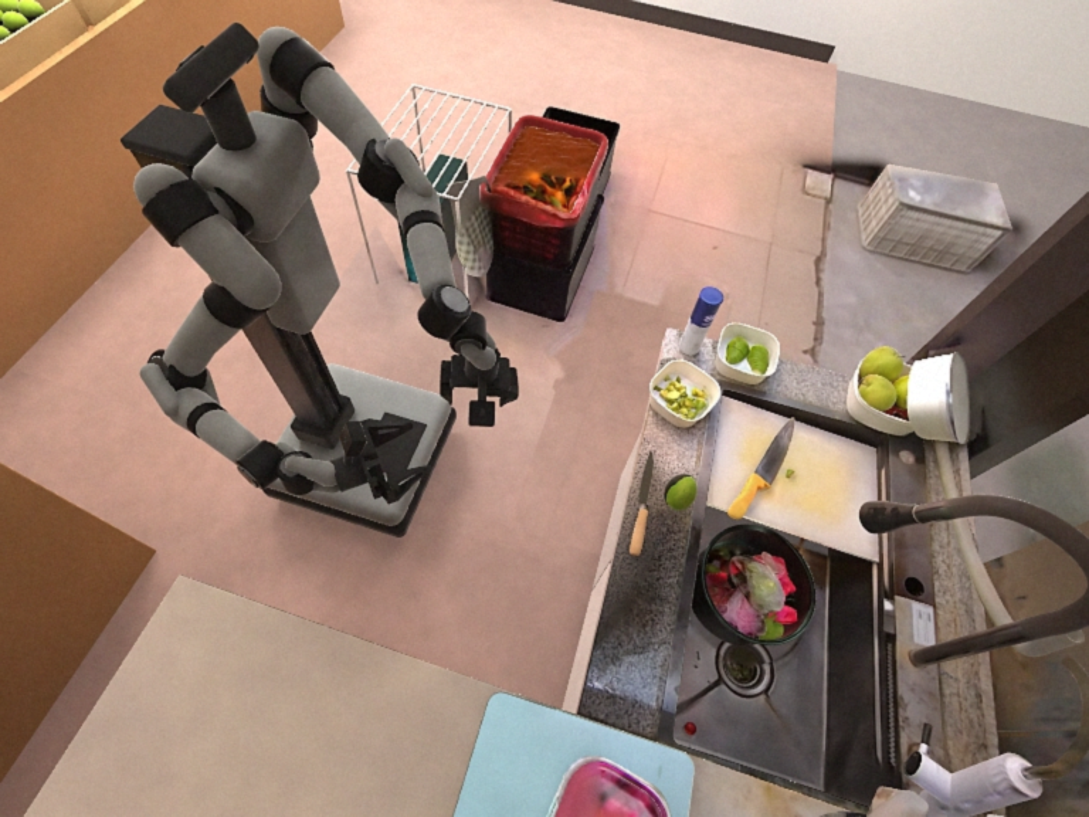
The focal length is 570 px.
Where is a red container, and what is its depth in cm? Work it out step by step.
Position in the image: (521, 179)
Edge pixels: (496, 157), (592, 185)
Apparent size = √((592 - 496)² + (185 - 157)²) = 100 px
True size ≈ 36.7 cm
Distance = focal length · true size / apparent size = 570 · 36.7 / 100 = 209.2 cm
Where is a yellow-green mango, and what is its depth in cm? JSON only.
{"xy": [886, 360], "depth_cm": 119.4}
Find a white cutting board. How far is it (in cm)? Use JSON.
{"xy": [820, 484], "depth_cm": 119.1}
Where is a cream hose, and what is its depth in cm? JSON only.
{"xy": [984, 585], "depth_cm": 94.4}
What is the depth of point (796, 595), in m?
1.177
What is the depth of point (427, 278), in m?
0.845
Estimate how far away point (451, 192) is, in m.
1.975
